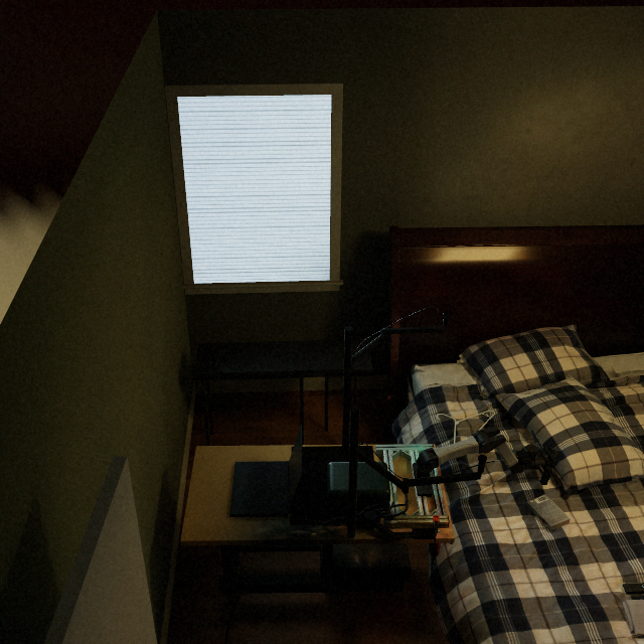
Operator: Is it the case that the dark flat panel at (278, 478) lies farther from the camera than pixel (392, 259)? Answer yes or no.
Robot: no
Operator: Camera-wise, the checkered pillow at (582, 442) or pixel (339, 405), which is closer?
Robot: checkered pillow at (582, 442)
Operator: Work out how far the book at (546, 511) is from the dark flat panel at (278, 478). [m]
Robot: 1.22
